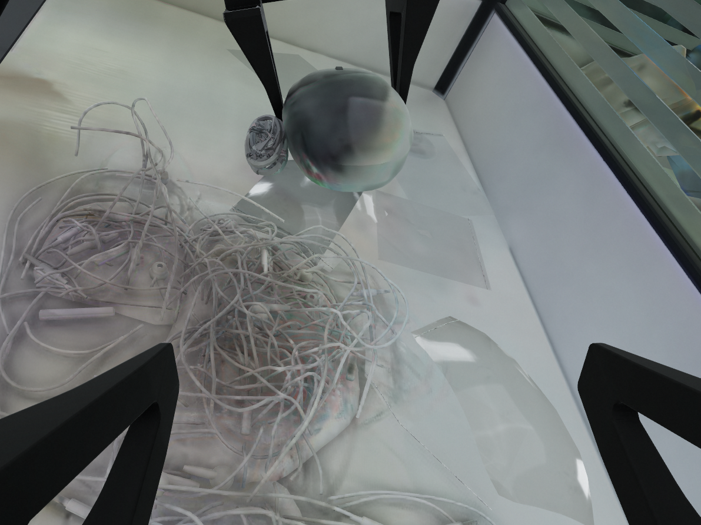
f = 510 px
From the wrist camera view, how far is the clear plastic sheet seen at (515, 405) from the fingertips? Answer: 27.0 centimeters
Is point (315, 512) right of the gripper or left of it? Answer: left
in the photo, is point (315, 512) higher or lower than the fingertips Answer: lower
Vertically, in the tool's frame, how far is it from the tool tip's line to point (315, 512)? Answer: 17.6 centimeters down
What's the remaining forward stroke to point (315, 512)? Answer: 8.9 centimeters
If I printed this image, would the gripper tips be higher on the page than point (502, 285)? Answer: no
